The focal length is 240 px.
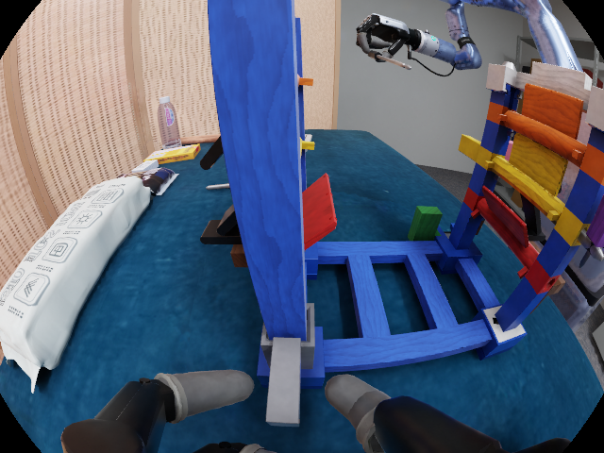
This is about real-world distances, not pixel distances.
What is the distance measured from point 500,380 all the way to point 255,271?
0.763ft

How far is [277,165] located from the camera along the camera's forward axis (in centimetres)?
6.1

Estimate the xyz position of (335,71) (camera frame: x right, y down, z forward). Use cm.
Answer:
(16.9, -78.5, 101.7)

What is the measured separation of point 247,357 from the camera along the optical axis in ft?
0.55

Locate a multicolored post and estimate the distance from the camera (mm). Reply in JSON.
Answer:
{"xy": [560, 252], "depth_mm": 91}

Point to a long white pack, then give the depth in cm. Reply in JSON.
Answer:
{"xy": [90, 242], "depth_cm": 20.2}

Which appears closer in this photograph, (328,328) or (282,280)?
(282,280)

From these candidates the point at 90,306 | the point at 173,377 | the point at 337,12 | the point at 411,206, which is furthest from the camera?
the point at 337,12

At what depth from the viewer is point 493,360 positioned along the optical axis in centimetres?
14.5

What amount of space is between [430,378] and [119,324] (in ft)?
0.96

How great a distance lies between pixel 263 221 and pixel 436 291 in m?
0.19

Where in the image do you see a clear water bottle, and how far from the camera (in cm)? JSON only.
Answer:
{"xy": [167, 113], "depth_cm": 55.5}

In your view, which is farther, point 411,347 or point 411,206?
point 411,206

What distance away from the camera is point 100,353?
0.478 ft

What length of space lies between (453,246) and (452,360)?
128 millimetres

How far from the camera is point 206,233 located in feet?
0.50

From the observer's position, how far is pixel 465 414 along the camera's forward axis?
0.368 ft

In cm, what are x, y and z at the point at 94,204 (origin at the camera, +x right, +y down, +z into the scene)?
(-29.3, -3.1, 24.5)

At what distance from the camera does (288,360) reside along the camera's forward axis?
3.95 inches

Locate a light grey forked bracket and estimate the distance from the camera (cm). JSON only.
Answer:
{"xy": [282, 388], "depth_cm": 8.9}

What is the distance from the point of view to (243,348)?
175mm
